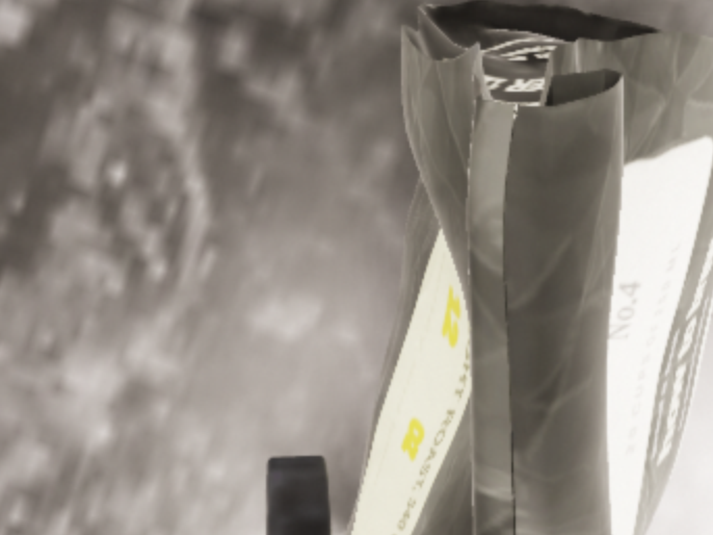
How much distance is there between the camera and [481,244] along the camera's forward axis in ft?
0.478

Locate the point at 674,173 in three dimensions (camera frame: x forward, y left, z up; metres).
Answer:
(0.220, -0.053, 0.016)

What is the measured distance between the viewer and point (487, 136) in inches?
5.74

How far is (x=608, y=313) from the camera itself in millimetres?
169

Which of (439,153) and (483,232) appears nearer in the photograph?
(483,232)

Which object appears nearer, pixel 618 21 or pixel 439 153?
pixel 439 153

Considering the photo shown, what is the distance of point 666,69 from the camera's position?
0.675 ft

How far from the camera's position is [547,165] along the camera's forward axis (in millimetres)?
148

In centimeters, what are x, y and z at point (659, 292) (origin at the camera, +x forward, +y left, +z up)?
(23.0, -5.3, -0.4)

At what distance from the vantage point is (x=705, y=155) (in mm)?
226

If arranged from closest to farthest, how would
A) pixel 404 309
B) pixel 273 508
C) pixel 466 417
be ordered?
pixel 273 508
pixel 466 417
pixel 404 309

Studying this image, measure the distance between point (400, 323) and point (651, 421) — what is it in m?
0.052

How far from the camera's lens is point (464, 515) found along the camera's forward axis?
8.25 inches

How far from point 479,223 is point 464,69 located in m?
0.047

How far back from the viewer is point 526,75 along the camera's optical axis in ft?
0.767
